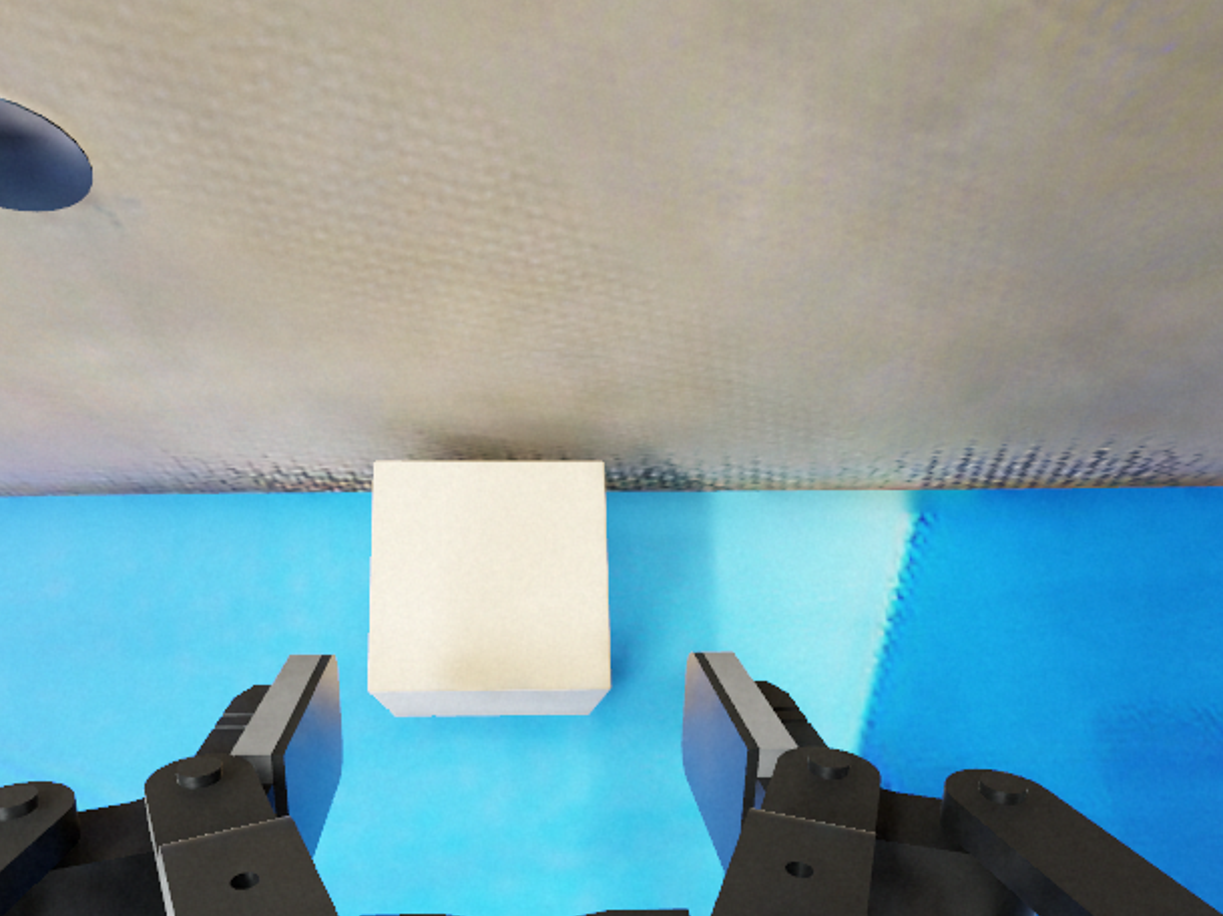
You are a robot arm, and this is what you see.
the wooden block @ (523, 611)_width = 4.8 centimetres
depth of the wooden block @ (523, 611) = 19.3 centimetres
